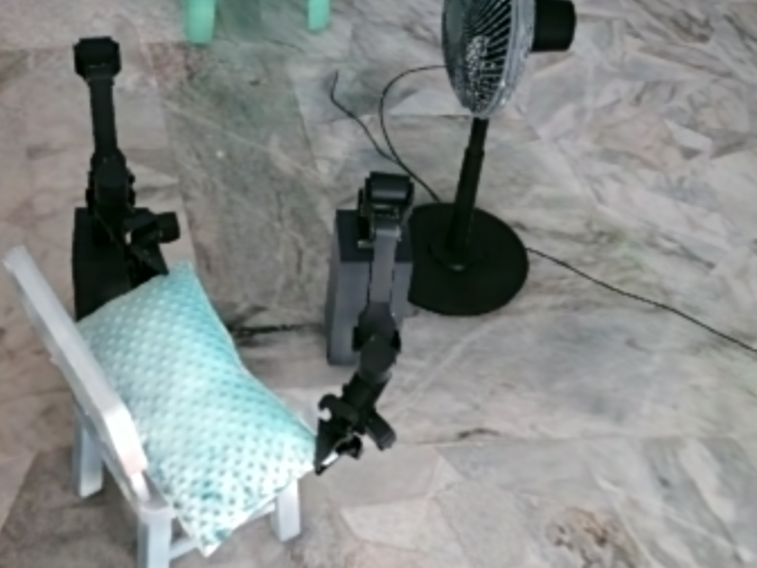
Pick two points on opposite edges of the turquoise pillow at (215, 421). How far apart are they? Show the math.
Actual size ≈ 42.6 cm
Opposite edges: (127, 293), (270, 500)
Size in the image = √((270 − 127)² + (500 − 293)²) = 252 px
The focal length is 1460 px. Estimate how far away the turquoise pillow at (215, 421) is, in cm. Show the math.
Distance from the camera = focal length × actual size ÷ size in the image = 1460 × 42.6 ÷ 252 = 246.8 cm
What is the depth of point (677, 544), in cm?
280.6
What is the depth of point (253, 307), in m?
3.091
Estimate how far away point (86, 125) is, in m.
3.410
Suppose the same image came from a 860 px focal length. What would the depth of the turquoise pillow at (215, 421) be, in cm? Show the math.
Distance from the camera = focal length × actual size ÷ size in the image = 860 × 42.6 ÷ 252 = 145.4 cm
